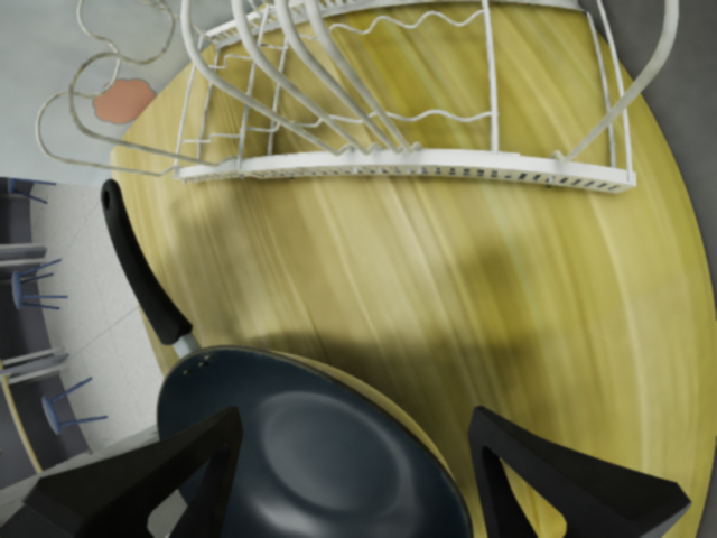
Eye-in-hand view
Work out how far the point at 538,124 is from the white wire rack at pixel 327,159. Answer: about 165mm
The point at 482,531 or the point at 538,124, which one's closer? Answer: the point at 538,124
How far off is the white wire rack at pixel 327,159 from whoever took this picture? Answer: about 220mm
